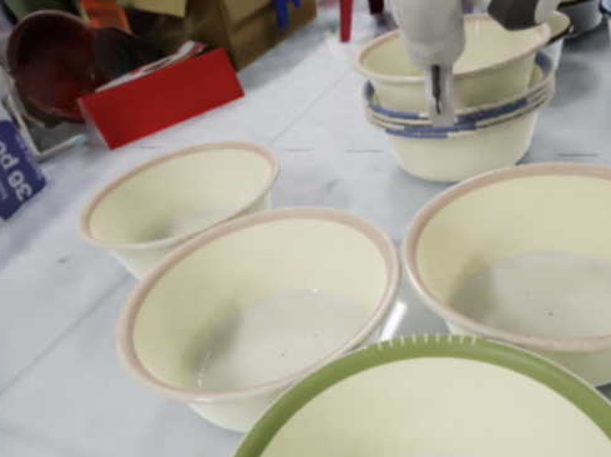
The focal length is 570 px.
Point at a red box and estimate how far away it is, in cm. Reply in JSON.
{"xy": [114, 107], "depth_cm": 159.1}
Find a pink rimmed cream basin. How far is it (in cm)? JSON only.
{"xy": [551, 230], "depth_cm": 83.7}
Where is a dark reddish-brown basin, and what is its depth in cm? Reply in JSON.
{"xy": [49, 44], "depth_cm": 185.8}
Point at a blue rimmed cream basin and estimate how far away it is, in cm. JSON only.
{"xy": [457, 152], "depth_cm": 101.0}
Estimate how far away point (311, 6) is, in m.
2.40
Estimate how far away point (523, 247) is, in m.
0.85
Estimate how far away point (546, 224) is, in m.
0.84
